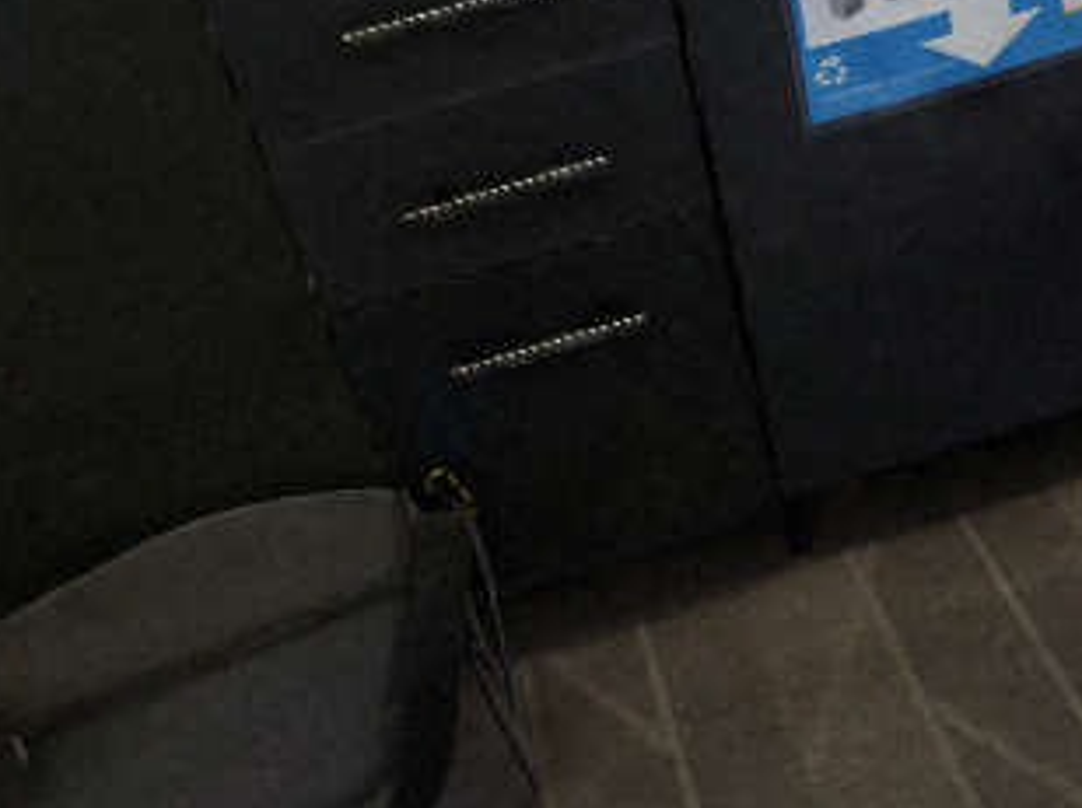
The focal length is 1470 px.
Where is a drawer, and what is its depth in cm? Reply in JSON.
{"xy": [530, 410], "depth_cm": 118.2}
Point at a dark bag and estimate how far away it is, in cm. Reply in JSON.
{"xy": [243, 715], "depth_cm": 106.7}
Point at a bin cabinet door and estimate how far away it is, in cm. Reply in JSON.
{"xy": [1069, 162], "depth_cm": 117.3}
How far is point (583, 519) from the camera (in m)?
1.24
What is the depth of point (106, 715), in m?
1.05
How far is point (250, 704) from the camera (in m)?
1.07
